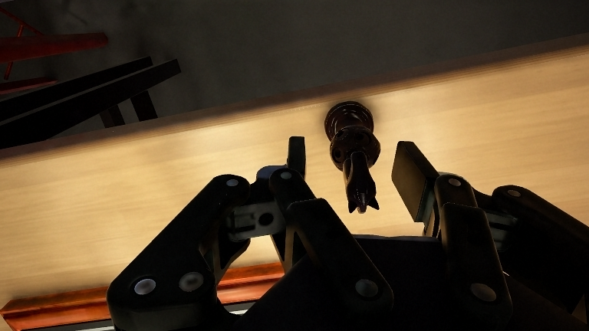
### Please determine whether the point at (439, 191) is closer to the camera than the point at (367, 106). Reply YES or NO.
YES.

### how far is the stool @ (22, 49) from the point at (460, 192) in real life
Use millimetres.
1065 mm.

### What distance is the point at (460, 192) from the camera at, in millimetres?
118 mm.

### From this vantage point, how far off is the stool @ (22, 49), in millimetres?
845 mm.

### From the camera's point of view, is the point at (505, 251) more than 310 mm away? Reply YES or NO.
NO.

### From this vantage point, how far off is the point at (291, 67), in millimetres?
1168 mm.

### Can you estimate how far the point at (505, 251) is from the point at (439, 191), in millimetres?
36 mm.

